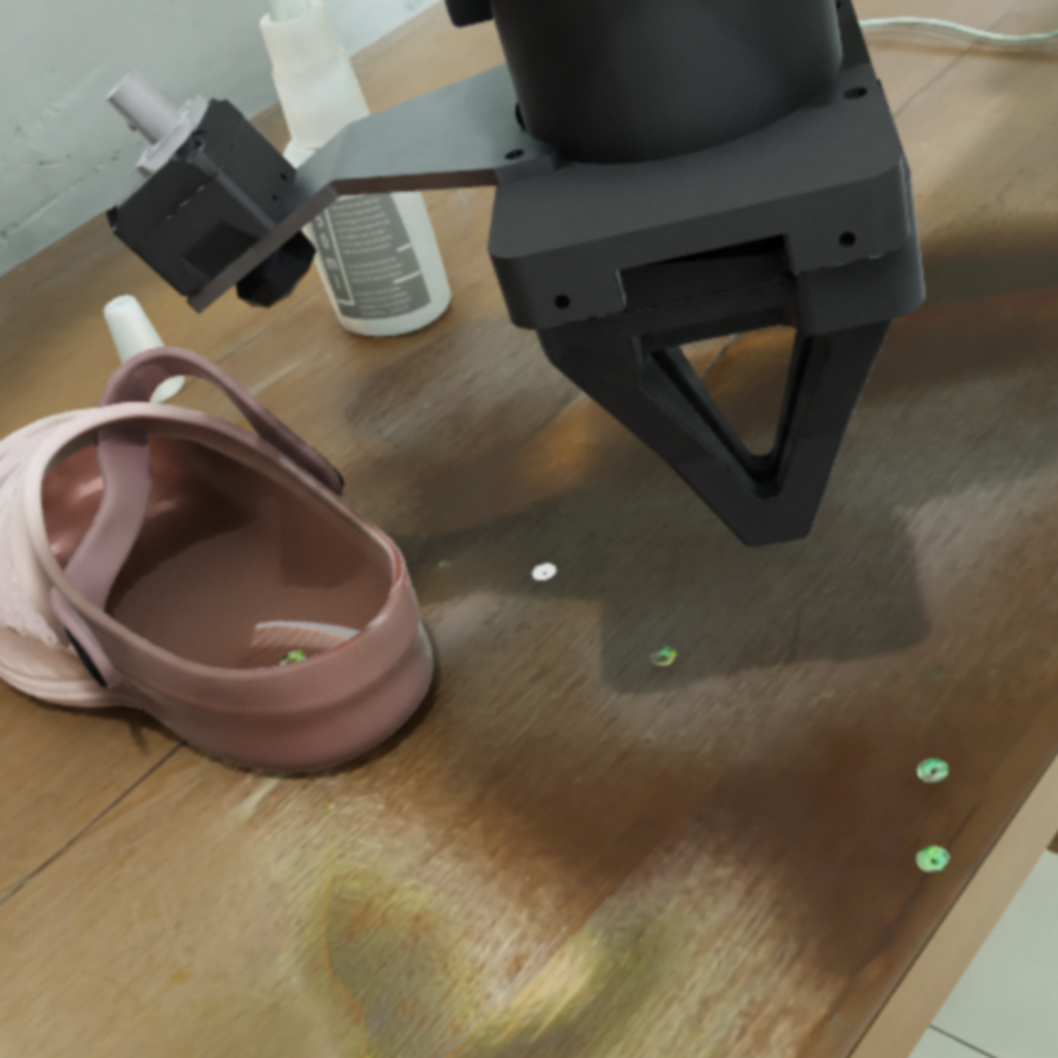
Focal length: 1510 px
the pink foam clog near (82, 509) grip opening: 84 mm.
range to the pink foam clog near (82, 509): 416 mm.
